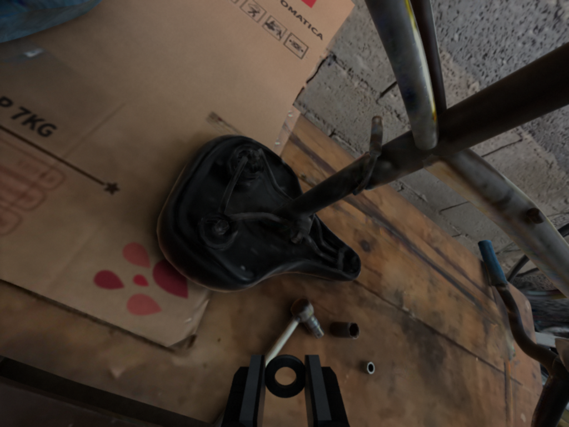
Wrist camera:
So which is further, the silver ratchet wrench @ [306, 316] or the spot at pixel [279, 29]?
spot at pixel [279, 29]

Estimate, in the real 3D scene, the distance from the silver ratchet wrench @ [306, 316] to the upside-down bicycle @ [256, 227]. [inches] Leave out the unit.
5.0

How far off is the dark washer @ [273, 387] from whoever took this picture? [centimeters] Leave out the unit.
13.2

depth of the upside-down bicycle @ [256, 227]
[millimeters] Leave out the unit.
340

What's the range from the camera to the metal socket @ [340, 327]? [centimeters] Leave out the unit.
36.4

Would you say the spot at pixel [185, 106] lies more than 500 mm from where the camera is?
Nope.

